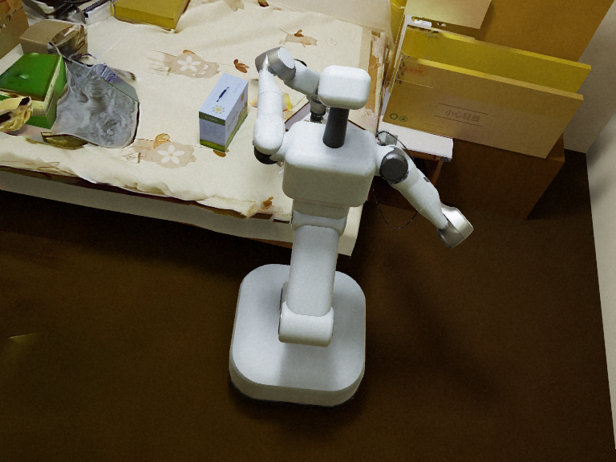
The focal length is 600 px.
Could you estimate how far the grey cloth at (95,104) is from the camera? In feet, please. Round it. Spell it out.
nine feet
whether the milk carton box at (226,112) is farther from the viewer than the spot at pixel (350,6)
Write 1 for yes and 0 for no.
0
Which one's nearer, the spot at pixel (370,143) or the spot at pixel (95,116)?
the spot at pixel (370,143)
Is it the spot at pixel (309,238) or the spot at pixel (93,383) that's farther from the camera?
the spot at pixel (93,383)
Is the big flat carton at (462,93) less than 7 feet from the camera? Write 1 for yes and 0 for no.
0
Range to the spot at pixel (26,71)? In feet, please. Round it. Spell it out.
eight feet
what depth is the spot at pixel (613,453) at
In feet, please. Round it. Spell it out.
nine feet
